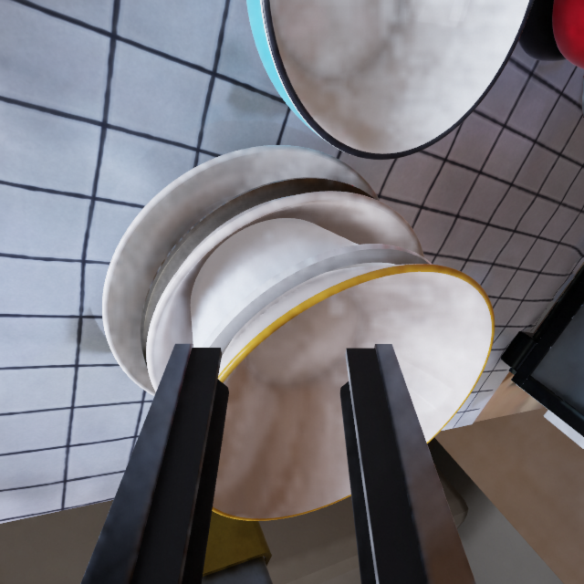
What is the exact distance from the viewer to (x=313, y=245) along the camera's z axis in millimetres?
175

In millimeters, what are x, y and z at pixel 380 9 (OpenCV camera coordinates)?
(49, -156, 212)

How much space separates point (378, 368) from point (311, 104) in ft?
0.527

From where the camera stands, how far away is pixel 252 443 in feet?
0.671

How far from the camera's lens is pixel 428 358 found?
216 millimetres

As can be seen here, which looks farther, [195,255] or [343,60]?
[343,60]

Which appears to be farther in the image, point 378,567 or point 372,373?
point 372,373

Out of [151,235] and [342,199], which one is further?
[151,235]

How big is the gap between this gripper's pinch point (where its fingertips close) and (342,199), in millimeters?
100

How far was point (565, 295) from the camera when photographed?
478mm

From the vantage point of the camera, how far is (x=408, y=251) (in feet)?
0.540

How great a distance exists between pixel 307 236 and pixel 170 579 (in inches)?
5.82

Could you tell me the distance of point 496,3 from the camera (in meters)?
0.190

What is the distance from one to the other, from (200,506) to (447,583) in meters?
0.050

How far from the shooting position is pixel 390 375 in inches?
3.60

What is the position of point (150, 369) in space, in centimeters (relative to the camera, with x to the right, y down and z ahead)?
(-6.9, 3.8, 18.6)

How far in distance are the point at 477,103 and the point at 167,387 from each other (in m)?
0.202

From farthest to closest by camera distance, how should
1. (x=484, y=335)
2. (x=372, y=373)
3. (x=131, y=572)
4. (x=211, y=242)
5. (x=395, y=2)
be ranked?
(x=395, y=2), (x=484, y=335), (x=211, y=242), (x=372, y=373), (x=131, y=572)

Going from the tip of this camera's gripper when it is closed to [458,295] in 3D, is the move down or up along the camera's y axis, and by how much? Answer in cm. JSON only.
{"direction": "up", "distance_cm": 2.1}

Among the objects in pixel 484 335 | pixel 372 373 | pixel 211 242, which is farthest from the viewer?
pixel 484 335

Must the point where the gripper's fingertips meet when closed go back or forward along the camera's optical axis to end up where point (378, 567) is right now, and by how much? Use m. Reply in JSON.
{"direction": "back", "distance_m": 0.042}

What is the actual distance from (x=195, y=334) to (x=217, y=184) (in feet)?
0.272

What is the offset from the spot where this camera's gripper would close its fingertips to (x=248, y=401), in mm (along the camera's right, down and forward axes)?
(-22, 38, 104)

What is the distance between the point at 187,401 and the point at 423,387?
171 millimetres

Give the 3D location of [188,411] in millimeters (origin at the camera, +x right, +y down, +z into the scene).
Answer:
(-23, 27, 85)

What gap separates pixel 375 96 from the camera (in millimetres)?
222

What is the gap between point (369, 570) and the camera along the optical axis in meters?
0.076
